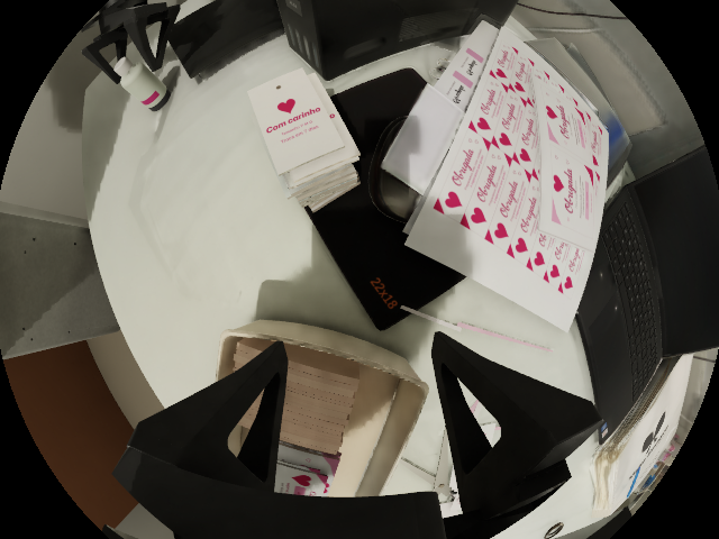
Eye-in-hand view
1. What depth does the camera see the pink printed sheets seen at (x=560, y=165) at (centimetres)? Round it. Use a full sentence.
The depth of the pink printed sheets seen at (x=560, y=165) is 19 cm.
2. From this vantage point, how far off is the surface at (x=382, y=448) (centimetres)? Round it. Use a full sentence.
The surface at (x=382, y=448) lies at roughly 18 cm from the camera.
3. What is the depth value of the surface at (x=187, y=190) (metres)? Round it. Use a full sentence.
The estimated depth of the surface at (x=187, y=190) from the camera is 0.21 m.
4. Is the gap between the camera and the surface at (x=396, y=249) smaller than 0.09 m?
no
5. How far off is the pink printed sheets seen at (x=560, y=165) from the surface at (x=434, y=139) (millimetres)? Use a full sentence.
A straight line from the surface at (x=434, y=139) to the pink printed sheets seen at (x=560, y=165) would be 143 mm long.
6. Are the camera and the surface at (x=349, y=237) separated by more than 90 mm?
yes
